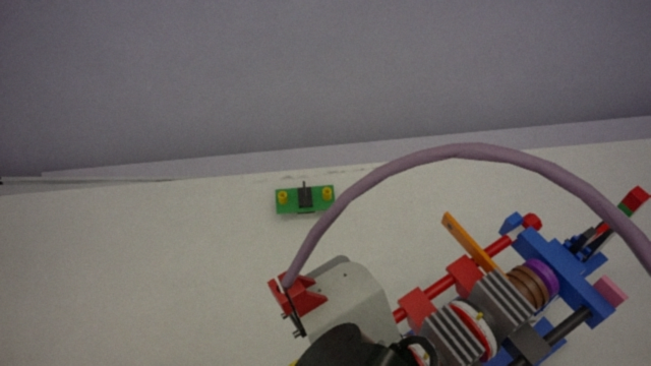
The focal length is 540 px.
**Question:** depth from camera for the green rectangular board located at (311, 200)
**Answer:** Close to 75 centimeters.

**Question:** Work out how far the black block red pointer located at (590, 237) is from the camera's viewpoint.
**Answer:** Somewhere near 52 centimeters.

**Question:** Which is at a greater distance from the camera, the point at (633, 328) or the red rod located at (505, 243)?
**Answer:** That would be the point at (633, 328).

**Question:** What's the camera's distance to the heat sink located at (491, 302)?
**Answer:** That's 50 centimeters.

